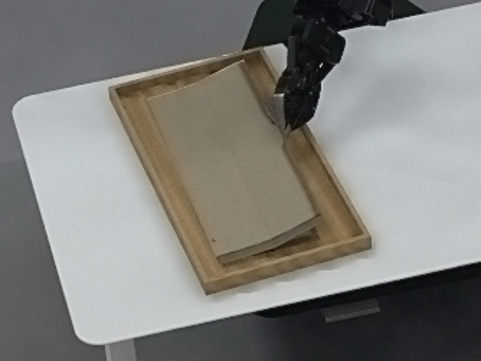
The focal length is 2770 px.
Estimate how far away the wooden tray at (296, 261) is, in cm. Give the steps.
True size ≈ 24.9 cm
Edges: (206, 287), (365, 242)
Size in the image = sqrt((365 - 206)^2 + (287 - 242)^2) = 165 px
Depth = focal length * true size / size in the image = 2770 * 24.9 / 165 = 418.0 cm
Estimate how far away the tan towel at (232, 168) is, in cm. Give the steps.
True size ≈ 17.0 cm
Edges: (186, 189), (287, 145)
Size in the image = sqrt((287 - 186)^2 + (189 - 145)^2) = 110 px
Depth = focal length * true size / size in the image = 2770 * 17.0 / 110 = 428.1 cm
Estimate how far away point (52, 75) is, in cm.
573.8
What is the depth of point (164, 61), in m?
5.75
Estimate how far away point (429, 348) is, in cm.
508.3
